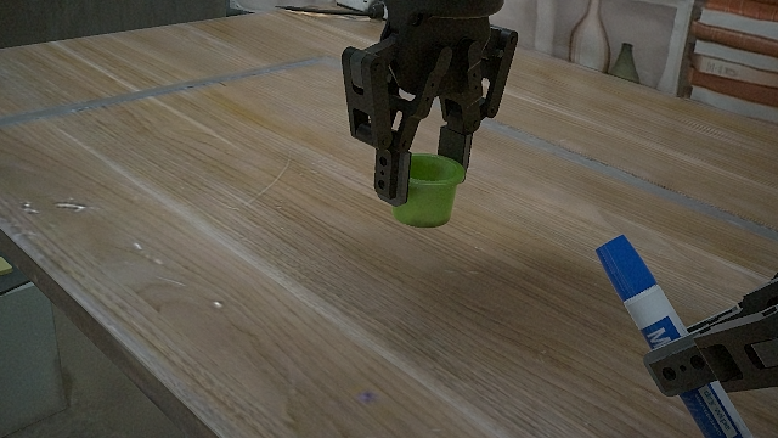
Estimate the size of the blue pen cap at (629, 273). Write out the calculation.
True size: about 2.8 cm
Endpoints: (610, 241), (640, 293)
Size in pixels = sqrt((640 - 610)^2 + (293 - 241)^2) = 60 px
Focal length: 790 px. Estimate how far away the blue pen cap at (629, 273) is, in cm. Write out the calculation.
Distance = focal length * true size / size in pixels = 790 * 2.8 / 60 = 36.9 cm
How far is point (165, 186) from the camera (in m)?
0.643
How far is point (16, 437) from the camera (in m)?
1.558
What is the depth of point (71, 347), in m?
1.811
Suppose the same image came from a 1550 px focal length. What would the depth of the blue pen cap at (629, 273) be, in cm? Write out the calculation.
Distance = focal length * true size / size in pixels = 1550 * 2.8 / 60 = 72.3 cm
